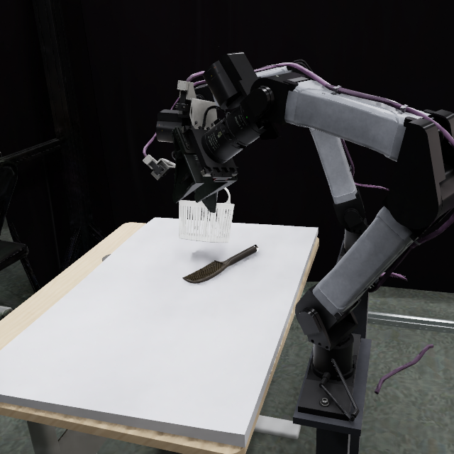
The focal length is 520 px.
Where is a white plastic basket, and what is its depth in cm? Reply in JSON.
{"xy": [225, 221], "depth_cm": 123.9}
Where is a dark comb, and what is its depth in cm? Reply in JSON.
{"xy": [213, 267], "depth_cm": 122.5}
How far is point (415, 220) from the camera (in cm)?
62.0
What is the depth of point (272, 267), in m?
1.23
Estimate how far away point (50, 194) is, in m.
2.46
